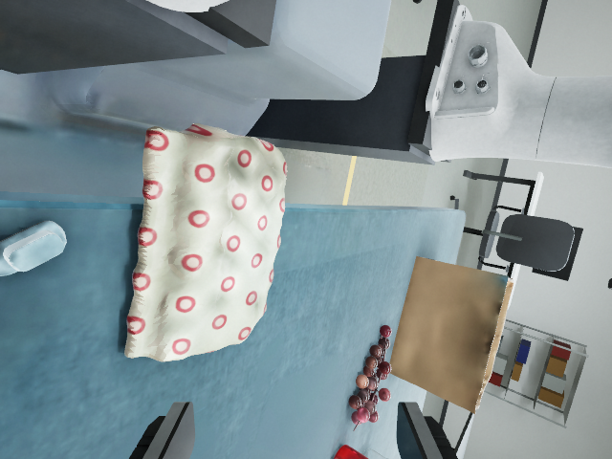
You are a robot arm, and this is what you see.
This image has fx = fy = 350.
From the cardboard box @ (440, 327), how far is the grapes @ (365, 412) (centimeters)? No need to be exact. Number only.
21

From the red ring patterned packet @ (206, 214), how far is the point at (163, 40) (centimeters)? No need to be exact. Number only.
12

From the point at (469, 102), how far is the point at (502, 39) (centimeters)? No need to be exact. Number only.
9

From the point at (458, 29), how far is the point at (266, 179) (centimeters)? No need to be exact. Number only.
44

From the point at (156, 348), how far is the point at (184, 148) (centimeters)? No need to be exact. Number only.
12

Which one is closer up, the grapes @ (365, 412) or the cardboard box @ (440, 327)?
grapes

